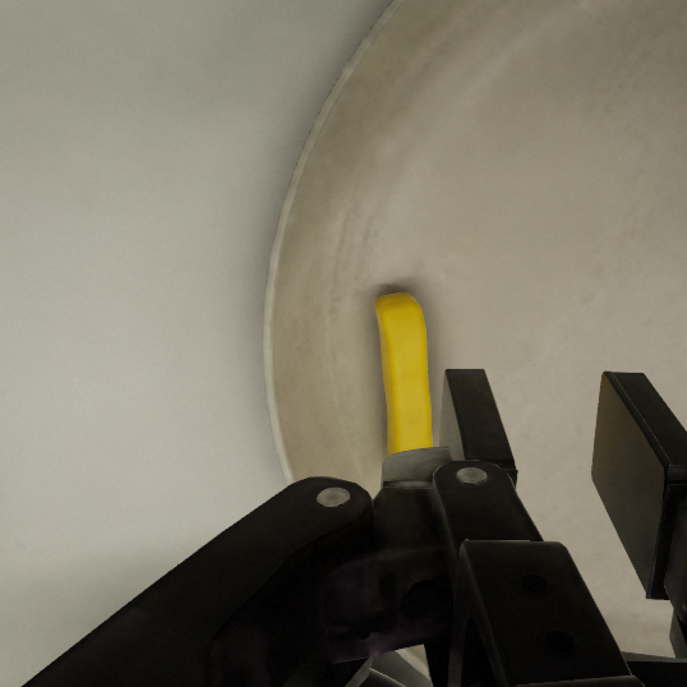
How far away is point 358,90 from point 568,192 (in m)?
0.065

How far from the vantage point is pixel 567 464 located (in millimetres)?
273

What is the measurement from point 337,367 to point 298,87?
2.97 inches

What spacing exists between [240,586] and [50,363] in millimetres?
189

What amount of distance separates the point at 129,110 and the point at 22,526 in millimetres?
135

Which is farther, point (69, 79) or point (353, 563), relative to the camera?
point (69, 79)

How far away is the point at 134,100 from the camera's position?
24.6 centimetres

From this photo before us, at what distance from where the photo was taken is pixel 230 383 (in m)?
0.273

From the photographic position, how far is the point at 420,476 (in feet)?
0.433

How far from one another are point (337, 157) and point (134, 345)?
0.085 meters

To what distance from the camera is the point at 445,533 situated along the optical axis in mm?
115

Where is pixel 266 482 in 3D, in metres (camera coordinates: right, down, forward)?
(-0.023, 0.042, 0.284)

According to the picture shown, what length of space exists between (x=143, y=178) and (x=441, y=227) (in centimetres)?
8.2

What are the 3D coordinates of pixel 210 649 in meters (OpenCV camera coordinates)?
(-0.013, 0.030, 0.092)

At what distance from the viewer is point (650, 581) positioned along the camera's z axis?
13.7 cm

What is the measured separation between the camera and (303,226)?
0.230m

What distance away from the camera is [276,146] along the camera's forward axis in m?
0.249

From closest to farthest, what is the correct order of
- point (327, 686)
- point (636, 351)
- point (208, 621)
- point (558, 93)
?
1. point (208, 621)
2. point (327, 686)
3. point (558, 93)
4. point (636, 351)

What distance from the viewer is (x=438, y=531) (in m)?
0.119

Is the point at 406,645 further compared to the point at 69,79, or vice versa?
the point at 69,79

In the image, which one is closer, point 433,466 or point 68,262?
point 433,466

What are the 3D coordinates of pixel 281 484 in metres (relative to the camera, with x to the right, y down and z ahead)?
(-0.019, 0.043, 0.284)

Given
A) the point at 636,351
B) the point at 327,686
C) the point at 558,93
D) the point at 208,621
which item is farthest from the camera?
the point at 636,351
